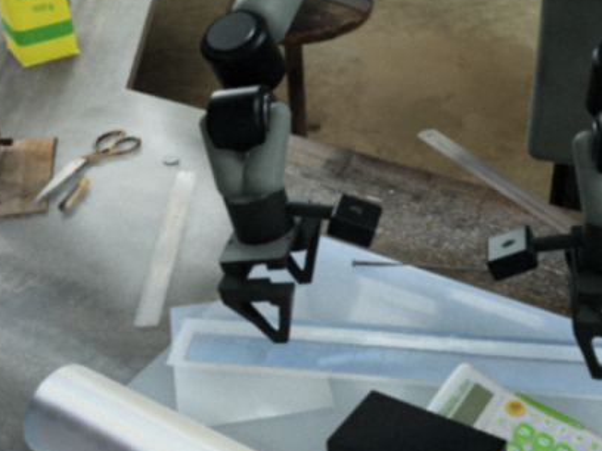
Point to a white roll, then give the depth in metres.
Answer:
(102,432), 0.756 metres

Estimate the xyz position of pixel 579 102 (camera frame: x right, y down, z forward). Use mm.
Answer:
(373, -165, 1241)

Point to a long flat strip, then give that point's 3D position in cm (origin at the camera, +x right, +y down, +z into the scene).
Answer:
[444, 366], at (14.0, 13.7, 89.5)

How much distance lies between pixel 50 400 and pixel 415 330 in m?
0.36

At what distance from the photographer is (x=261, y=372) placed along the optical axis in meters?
0.90

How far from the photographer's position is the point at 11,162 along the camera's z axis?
126.2 centimetres

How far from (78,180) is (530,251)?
63.2 cm

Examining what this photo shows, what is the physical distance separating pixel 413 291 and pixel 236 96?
313 mm

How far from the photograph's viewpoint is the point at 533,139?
4.259 ft

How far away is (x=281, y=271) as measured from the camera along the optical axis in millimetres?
1042

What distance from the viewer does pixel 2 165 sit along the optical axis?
4.123 feet

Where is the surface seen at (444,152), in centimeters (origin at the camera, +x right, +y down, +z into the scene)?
(19.1, -9.7, 123.6)

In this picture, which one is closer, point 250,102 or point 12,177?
point 250,102

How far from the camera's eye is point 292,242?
0.84 metres

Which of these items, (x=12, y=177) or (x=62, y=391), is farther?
(x=12, y=177)

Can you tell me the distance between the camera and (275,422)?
0.86 m

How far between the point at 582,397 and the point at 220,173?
39.4 centimetres

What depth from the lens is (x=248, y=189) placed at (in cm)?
82.4

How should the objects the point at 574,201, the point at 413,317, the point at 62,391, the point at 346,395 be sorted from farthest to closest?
1. the point at 574,201
2. the point at 413,317
3. the point at 346,395
4. the point at 62,391
